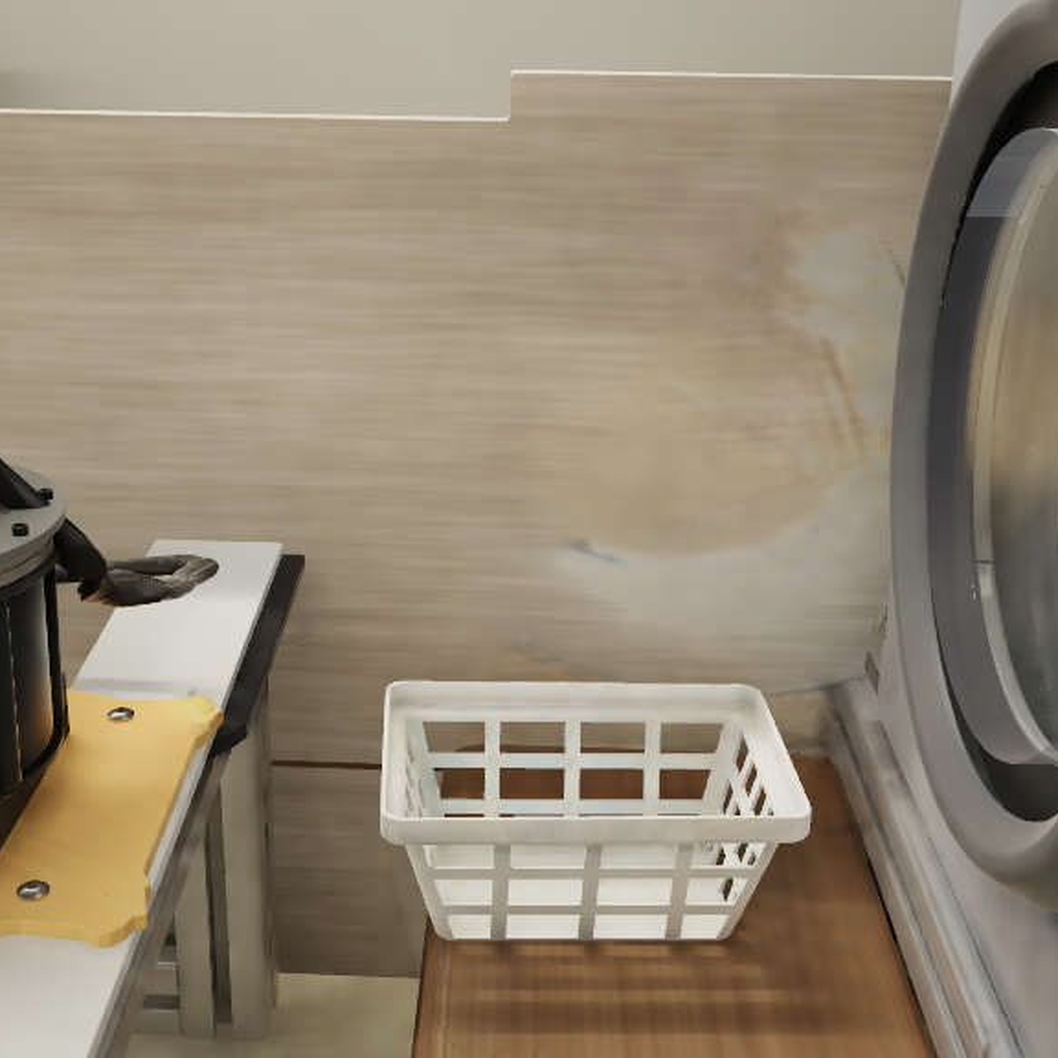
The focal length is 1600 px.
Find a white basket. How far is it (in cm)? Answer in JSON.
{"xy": [647, 860], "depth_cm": 63.3}
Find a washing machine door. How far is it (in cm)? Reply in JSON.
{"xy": [1044, 719], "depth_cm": 45.3}
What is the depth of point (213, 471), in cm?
68.4
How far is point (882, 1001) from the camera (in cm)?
55.6
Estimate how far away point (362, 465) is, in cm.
68.0
